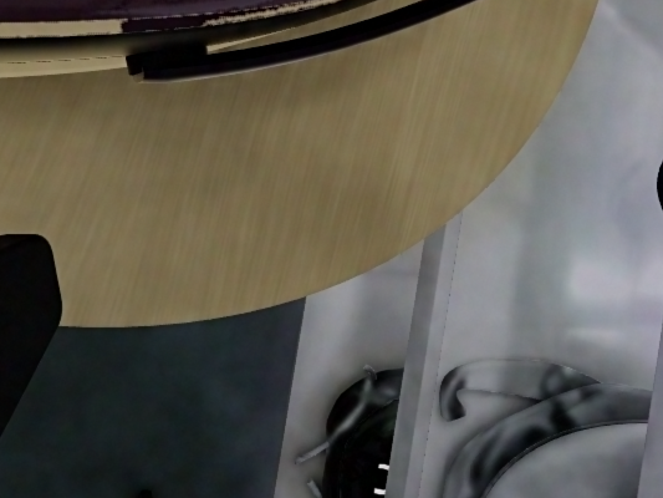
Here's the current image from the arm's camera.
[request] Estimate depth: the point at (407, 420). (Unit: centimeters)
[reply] 90.5
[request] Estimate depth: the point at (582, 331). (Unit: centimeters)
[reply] 100.0
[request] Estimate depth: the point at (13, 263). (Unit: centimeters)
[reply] 6.9
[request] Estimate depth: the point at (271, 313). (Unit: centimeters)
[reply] 116.2
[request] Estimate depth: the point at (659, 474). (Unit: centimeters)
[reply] 55.8
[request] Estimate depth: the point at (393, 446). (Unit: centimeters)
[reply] 92.9
